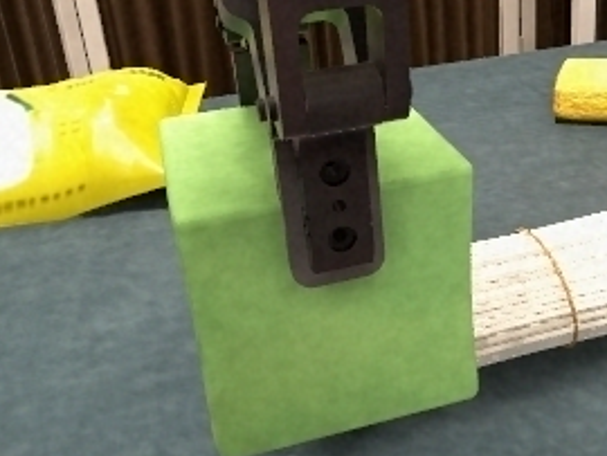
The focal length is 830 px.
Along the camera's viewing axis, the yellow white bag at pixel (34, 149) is 531 mm out.
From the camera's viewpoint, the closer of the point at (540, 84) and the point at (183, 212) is the point at (183, 212).
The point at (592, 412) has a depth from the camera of 320 mm.
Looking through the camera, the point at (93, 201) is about 530 mm away.
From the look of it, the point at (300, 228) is 186 mm from the camera.
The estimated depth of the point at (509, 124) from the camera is 592 mm.
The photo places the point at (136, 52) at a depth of 1028 mm.
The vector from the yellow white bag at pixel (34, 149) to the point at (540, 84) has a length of 389 mm.
